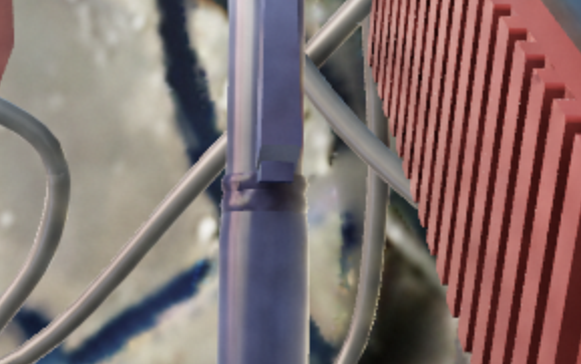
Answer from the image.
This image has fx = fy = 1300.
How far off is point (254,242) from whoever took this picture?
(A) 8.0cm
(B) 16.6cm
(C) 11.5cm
C

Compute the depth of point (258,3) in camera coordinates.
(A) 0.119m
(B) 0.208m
A

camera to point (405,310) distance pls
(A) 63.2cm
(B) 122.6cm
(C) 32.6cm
C

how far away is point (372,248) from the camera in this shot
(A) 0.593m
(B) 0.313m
B

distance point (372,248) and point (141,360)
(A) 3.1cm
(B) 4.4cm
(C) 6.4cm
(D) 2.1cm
C

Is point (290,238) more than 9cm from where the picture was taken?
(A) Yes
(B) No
A

